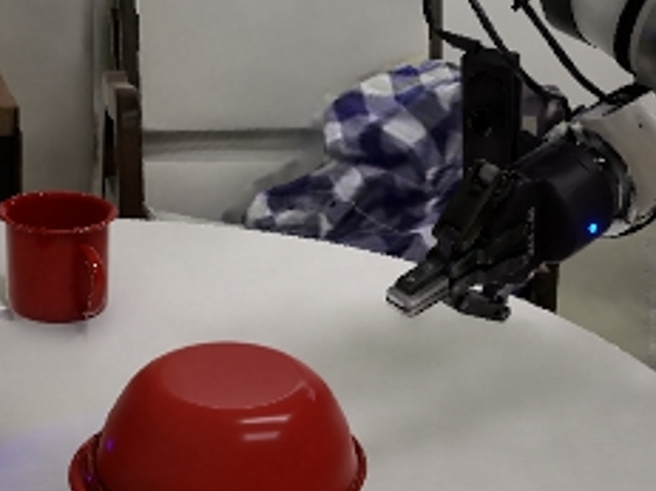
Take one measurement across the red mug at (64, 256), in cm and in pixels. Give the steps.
Real size ≈ 8.1 cm
Edges: (5, 256), (110, 256)
Size in pixels = 110 − 5 = 105 px
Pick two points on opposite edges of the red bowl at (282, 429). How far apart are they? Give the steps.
Real size ≈ 15.9 cm
Edges: (90, 441), (357, 441)
Size in pixels = 357 − 90 = 267 px
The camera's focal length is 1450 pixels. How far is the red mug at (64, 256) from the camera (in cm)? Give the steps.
Depth = focal length × real size ÷ size in pixels = 1450 × 8.1 ÷ 105 = 111.9 cm
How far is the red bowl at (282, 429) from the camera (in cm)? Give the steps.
Depth = focal length × real size ÷ size in pixels = 1450 × 15.9 ÷ 267 = 86.3 cm
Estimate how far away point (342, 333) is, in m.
1.175
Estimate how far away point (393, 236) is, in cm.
175.8
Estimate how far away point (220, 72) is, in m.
2.000
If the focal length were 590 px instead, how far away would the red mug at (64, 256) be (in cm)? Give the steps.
Depth = focal length × real size ÷ size in pixels = 590 × 8.1 ÷ 105 = 45.5 cm
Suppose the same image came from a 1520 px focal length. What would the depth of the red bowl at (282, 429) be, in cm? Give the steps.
Depth = focal length × real size ÷ size in pixels = 1520 × 15.9 ÷ 267 = 90.5 cm
